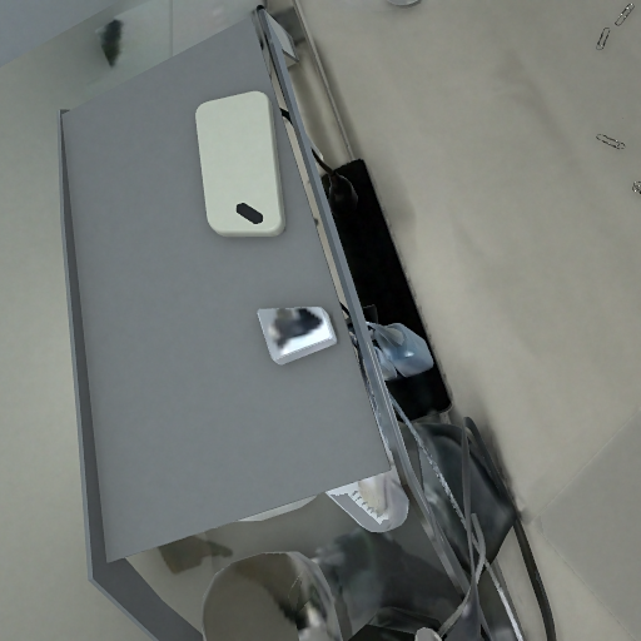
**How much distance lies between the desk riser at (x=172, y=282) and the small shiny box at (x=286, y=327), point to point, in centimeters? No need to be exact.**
12 cm

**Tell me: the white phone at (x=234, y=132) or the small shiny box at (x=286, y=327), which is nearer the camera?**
The small shiny box

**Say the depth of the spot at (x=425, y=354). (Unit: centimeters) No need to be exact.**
51 cm

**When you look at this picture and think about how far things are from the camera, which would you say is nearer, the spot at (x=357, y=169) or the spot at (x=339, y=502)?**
The spot at (x=339, y=502)

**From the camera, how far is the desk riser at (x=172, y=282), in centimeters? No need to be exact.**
48 cm

